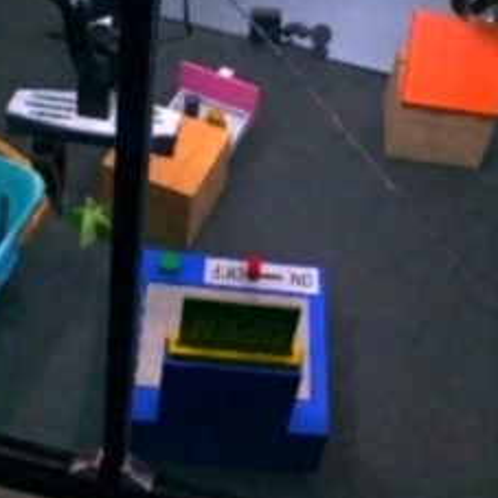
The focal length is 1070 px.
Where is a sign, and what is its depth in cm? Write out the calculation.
Pixel: (229, 325)
Edge pixels: (180, 320), (295, 331)
Apparent span = sqrt((295 - 180)^2 + (331 - 320)^2) = 116 px
Physical span: about 10.0 cm
Distance from the camera = focal length * physical span / apparent span = 1070 * 10.0 / 116 = 92.2 cm
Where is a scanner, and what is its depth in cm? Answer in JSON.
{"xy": [264, 433], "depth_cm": 102.0}
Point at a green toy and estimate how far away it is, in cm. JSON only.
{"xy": [84, 222], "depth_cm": 100.1}
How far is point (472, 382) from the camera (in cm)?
118.4
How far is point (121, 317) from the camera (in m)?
0.84
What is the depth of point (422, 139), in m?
1.39
